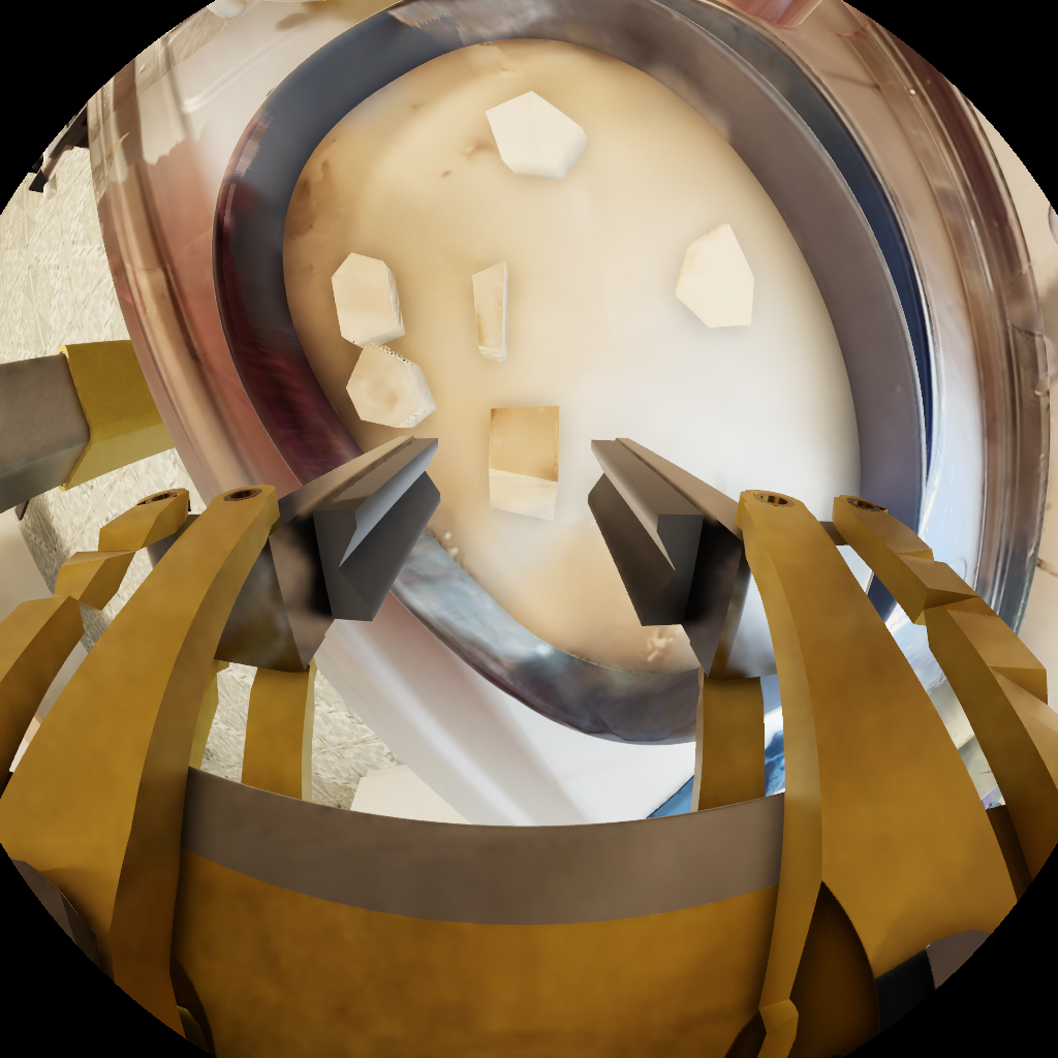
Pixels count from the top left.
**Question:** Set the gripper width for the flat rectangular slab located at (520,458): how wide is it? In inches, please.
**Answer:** That'd be about 1.1 in.

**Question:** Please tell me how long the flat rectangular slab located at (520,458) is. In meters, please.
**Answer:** Best guess, 0.047 m.

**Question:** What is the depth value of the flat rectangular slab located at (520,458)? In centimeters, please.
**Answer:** The flat rectangular slab located at (520,458) sits about 16.9 cm away.

